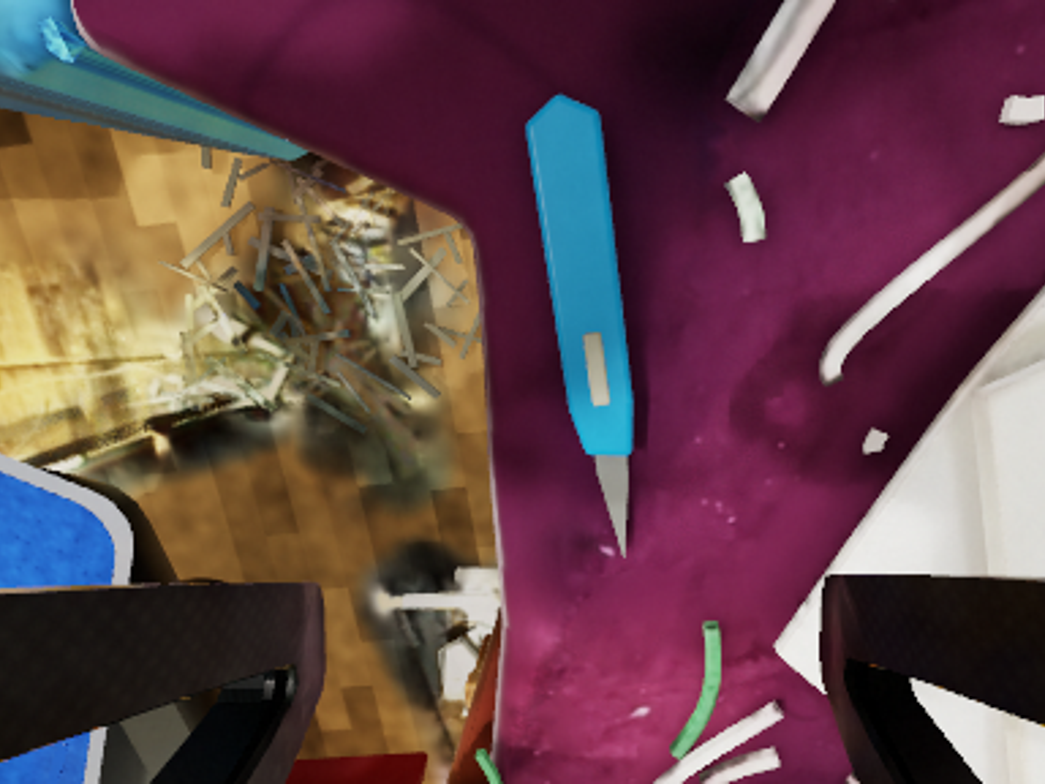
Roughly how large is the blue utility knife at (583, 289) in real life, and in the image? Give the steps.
Real span ~ 16.1 cm
Edge pixels: (559, 95), (613, 525)
Span in pixels = sqrt((613 - 559)**2 + (525 - 95)**2) = 433 px
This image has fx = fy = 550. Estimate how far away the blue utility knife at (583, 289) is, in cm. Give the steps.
Depth = focal length * real span / span in pixels = 550 * 16.1 / 433 = 20.5 cm
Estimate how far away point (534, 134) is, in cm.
18.9
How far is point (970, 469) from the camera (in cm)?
18.8
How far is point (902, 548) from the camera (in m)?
0.195
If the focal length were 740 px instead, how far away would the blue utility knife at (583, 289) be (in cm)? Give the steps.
Depth = focal length * real span / span in pixels = 740 * 16.1 / 433 = 27.5 cm
